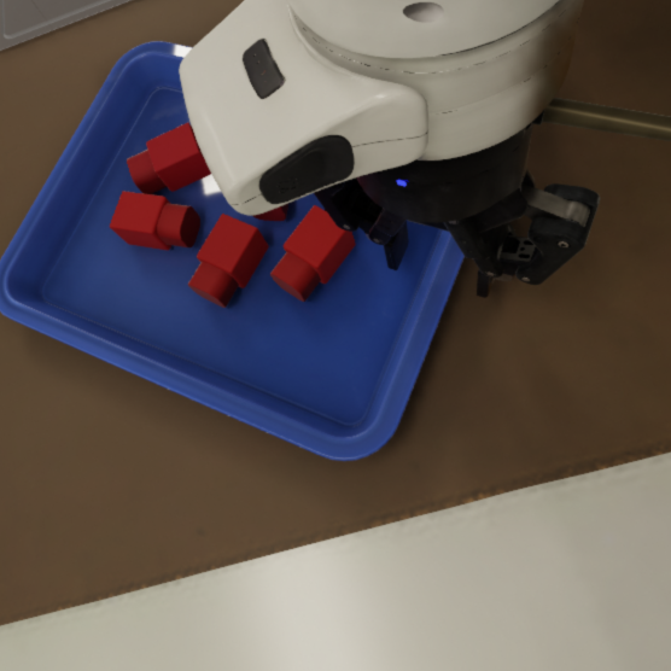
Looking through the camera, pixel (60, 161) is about 0.470 meters away.
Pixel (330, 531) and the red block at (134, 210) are 0.269 meters apart.
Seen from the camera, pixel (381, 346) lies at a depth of 0.411 meters.
